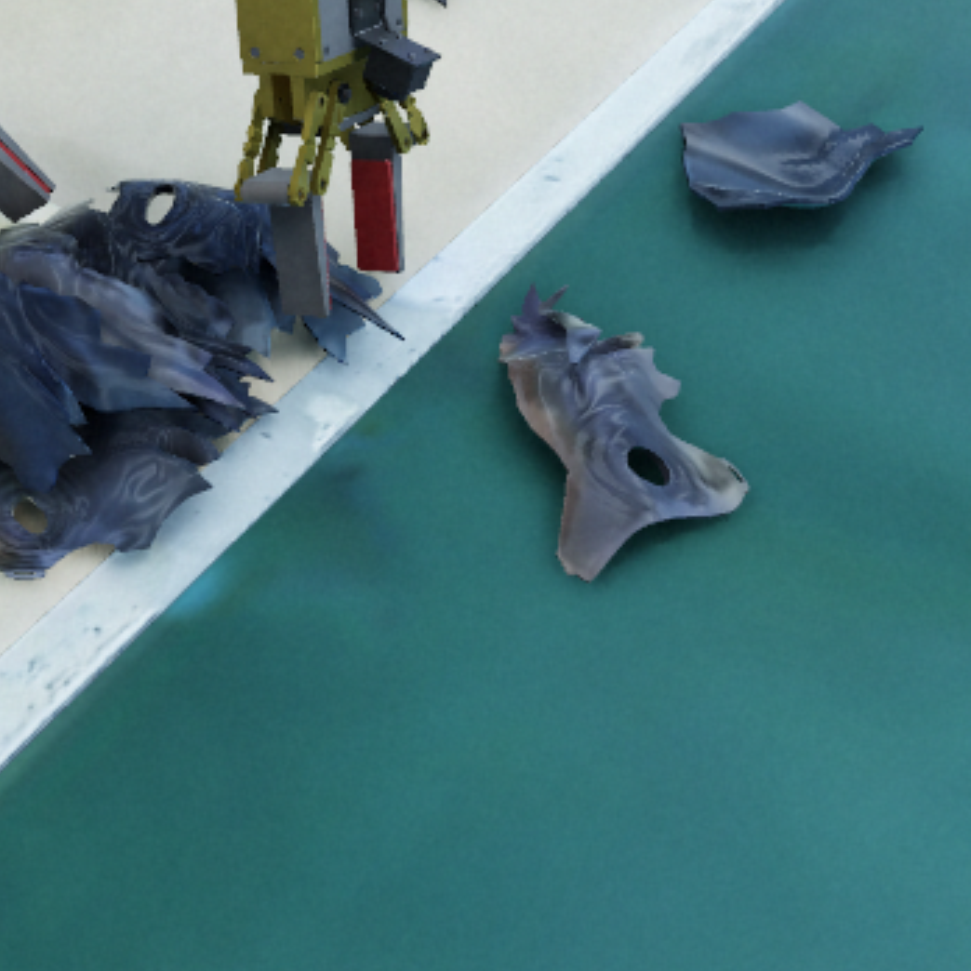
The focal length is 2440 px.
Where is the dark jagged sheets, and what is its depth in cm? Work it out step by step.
Pixel: (9, 389)
Edges: (39, 490), (48, 287)
Apparent size = √((48 - 39)² + (490 - 287)²) = 203 px
Physical size ≈ 9.0 cm
Depth = focal length · physical size / apparent size = 2440 · 9.0 / 203 = 108.2 cm
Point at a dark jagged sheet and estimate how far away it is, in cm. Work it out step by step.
Pixel: (827, 157)
Edges: (681, 160), (897, 149)
Apparent size = √((897 - 681)² + (160 - 149)²) = 216 px
Physical size ≈ 12.4 cm
Depth = focal length · physical size / apparent size = 2440 · 12.4 / 216 = 140.1 cm
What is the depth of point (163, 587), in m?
1.050
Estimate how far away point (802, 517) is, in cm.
116.1
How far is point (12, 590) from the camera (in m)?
1.032
